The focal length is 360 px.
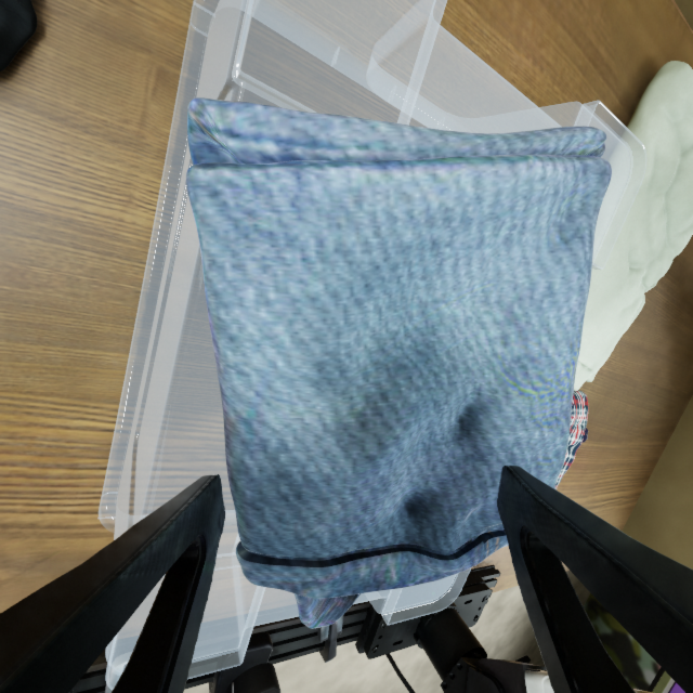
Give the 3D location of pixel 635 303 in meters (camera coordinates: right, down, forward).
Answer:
(0.361, -0.054, 0.445)

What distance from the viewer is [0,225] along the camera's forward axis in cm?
20.5

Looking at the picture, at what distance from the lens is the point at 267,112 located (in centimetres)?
10.4

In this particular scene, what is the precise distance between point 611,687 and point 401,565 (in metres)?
0.12

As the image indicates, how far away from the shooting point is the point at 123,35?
0.662 feet

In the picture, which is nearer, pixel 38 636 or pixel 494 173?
pixel 38 636

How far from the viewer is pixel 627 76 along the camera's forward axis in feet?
1.22

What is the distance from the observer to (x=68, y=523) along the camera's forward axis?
0.893 ft

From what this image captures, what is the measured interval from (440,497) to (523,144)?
0.16 metres

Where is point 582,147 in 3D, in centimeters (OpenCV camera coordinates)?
(9.9, -8.3, 14.9)

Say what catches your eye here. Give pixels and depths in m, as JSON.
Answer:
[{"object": "blue folded cloth", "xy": [419, 284], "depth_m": 0.141}]

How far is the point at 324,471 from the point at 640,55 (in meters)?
0.53

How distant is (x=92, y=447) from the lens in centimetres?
26.3

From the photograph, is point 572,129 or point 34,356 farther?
point 34,356

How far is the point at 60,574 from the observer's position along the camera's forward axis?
0.28m

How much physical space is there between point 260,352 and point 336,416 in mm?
38

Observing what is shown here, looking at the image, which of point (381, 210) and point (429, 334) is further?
point (429, 334)

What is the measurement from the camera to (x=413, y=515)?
0.18 meters
